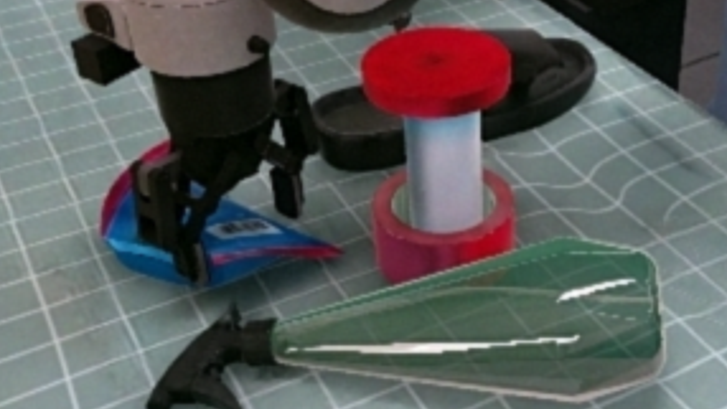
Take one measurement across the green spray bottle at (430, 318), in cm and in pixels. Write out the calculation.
Physical span ≈ 23.6 cm
Edge pixels: (287, 318), (663, 318)
Span in the image = 663 − 287 = 376 px
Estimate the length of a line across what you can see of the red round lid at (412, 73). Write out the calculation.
Physical span ≈ 9.5 cm
Edge pixels: (360, 73), (510, 73)
Span in the image = 510 − 360 = 150 px
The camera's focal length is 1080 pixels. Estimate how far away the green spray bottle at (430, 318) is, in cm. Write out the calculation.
Depth = focal length × physical span / span in the image = 1080 × 23.6 / 376 = 67.8 cm
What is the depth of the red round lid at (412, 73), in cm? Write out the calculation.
Depth = focal length × physical span / span in the image = 1080 × 9.5 / 150 = 68.4 cm
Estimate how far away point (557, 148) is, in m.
0.906
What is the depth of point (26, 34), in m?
1.089
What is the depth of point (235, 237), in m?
0.742
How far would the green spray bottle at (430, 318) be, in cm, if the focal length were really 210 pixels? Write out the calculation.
Depth = focal length × physical span / span in the image = 210 × 23.6 / 376 = 13.2 cm
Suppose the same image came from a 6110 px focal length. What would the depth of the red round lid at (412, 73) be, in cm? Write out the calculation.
Depth = focal length × physical span / span in the image = 6110 × 9.5 / 150 = 387.0 cm
